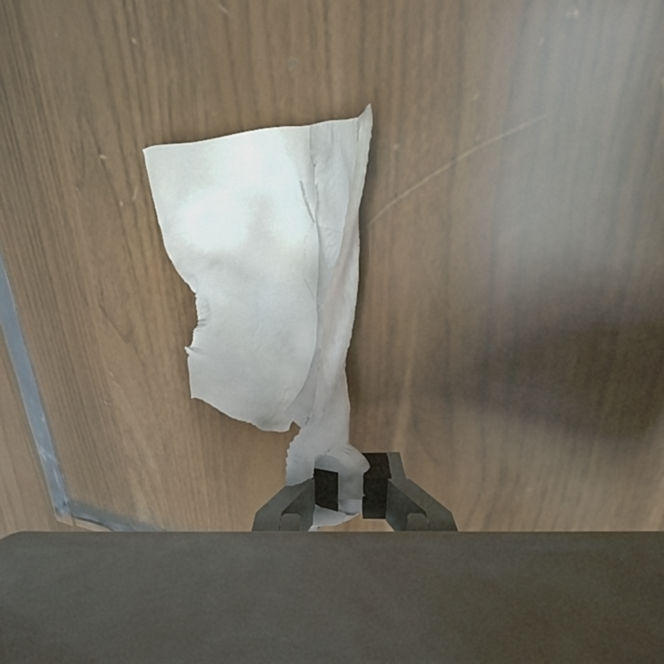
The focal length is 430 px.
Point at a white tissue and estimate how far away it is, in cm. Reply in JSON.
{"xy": [284, 244], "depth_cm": 18.8}
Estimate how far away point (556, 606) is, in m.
0.095
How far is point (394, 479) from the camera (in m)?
0.147
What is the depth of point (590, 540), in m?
0.112
